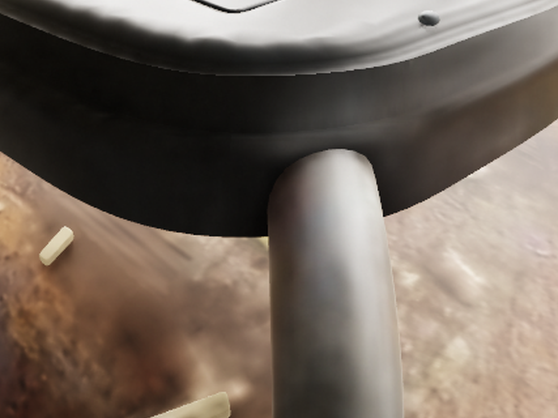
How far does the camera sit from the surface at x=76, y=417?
Around 20 cm.
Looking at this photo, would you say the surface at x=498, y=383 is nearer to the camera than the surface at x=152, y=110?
No.
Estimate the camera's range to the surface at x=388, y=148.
Roughly 11 cm.
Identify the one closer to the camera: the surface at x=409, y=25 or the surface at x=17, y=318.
The surface at x=409, y=25, it seems.
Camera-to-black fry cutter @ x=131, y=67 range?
10 cm or so.
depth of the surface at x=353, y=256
Estimated at 9 cm.
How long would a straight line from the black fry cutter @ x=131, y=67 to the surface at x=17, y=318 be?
16 cm or so.
